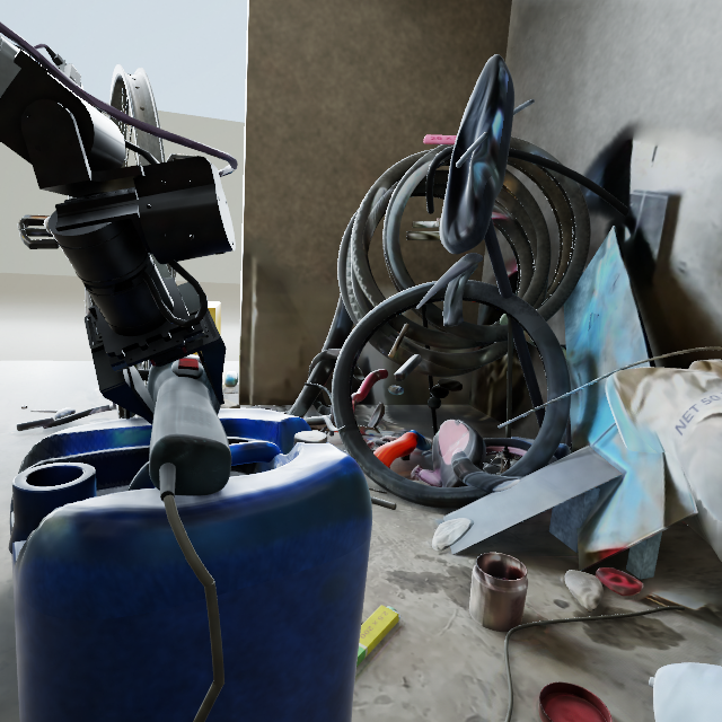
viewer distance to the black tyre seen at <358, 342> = 1620 mm
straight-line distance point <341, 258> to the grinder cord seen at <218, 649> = 1546 mm
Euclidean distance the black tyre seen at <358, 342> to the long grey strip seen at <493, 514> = 636 mm
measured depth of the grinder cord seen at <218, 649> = 319 mm
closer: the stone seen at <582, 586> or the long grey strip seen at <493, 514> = The stone
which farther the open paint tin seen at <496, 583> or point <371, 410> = Point <371, 410>
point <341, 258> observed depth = 1779 mm
